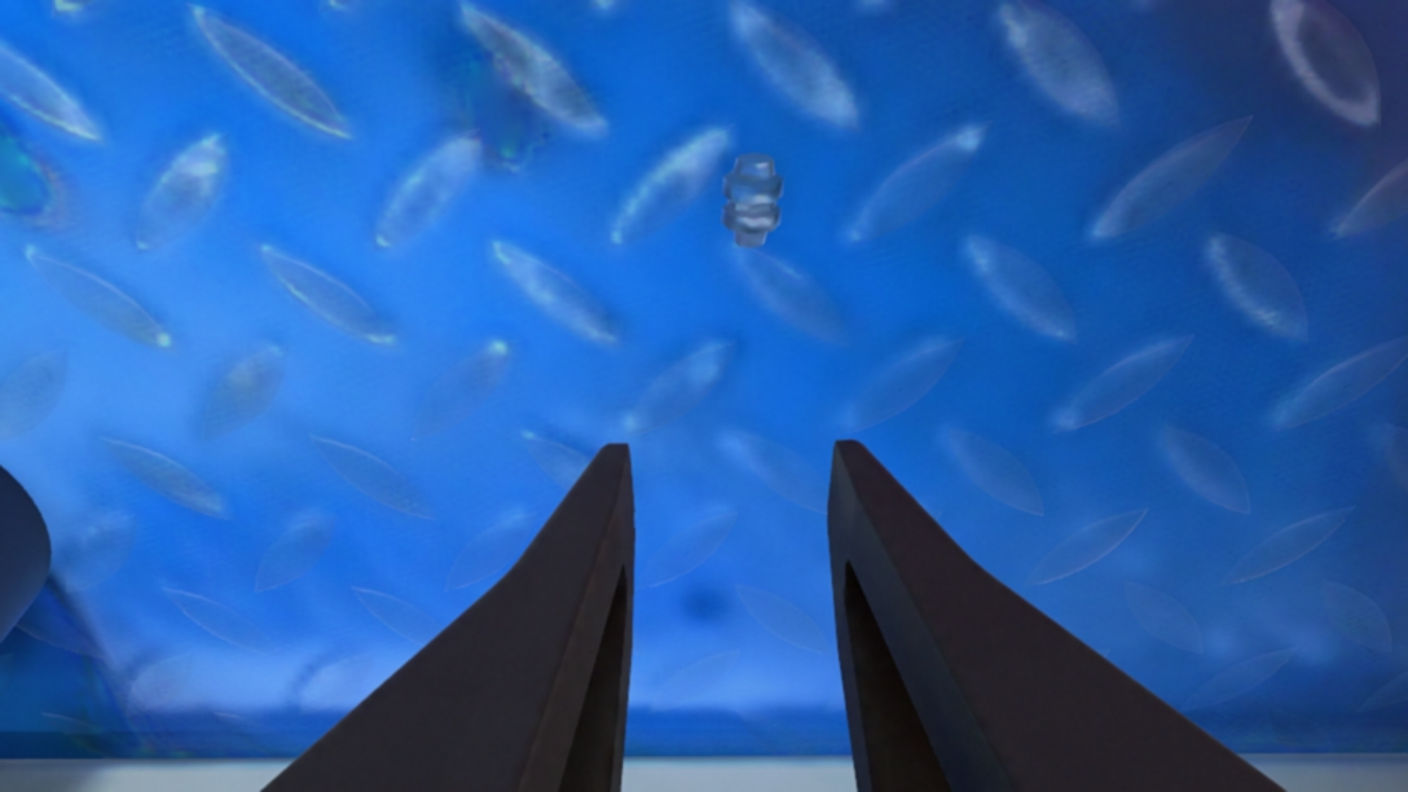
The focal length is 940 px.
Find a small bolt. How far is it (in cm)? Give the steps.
Position in the image: (752, 172)
Edges: (750, 247), (754, 152)
Size in pixels = √((754 - 750)² + (247 - 152)²) = 95 px
Physical size ≈ 1.7 cm
Distance = focal length · physical size / size in pixels = 940 · 1.7 / 95 = 16.8 cm
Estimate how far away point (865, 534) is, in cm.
9.5
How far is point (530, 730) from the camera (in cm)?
6.2
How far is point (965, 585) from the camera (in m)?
0.079
